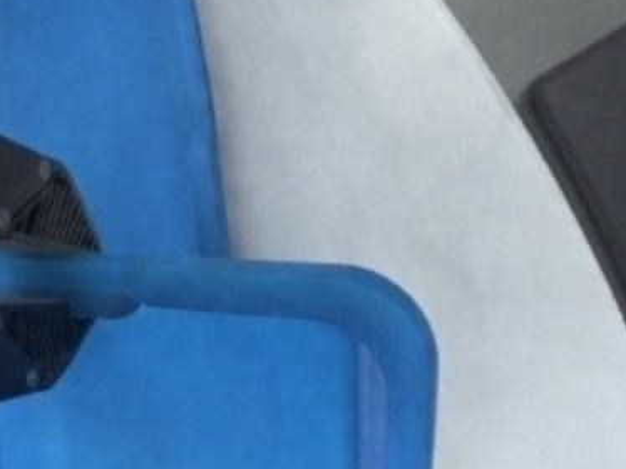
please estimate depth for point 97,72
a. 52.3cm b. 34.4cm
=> b.
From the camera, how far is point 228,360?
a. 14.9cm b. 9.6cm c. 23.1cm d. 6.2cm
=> c.
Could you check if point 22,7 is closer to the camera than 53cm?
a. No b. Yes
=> b.
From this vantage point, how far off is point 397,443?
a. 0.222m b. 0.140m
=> b.
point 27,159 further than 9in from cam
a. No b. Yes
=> a.
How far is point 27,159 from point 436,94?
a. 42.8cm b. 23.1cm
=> b.
